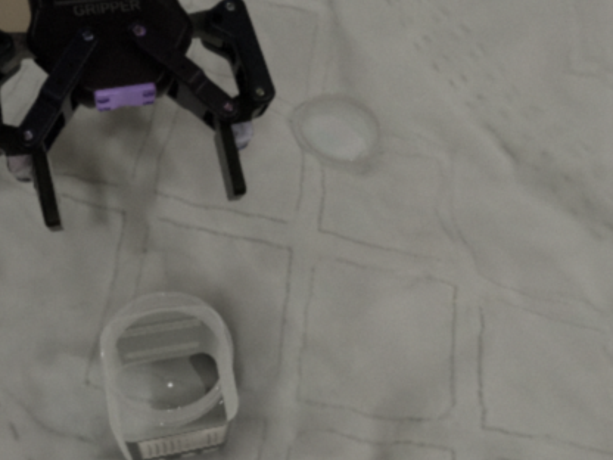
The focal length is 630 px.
Query: the spot at pixel <432, 260> vs the jar located at <170, 333>, which is further away
Result: The farther one is the spot at pixel <432, 260>.
Query: the spot at pixel <551, 93> vs the spot at pixel <71, 61>, which is further away
Result: The farther one is the spot at pixel <551, 93>.
Query: the spot at pixel <423, 27> vs the spot at pixel <214, 99>, which is further away
Result: The farther one is the spot at pixel <423, 27>.
Query: How far from the camera would you say the spot at pixel <507, 453> is, in centimeters?
Result: 36.7 cm or so.
Query: depth from camera for the spot at pixel <198, 264>
Use centimeters.
Result: Roughly 41.9 cm.
Query: Now find how far the spot at pixel <423, 27> is from the spot at pixel <71, 61>. Use centimeters.
Result: Roughly 36.2 cm in a straight line.
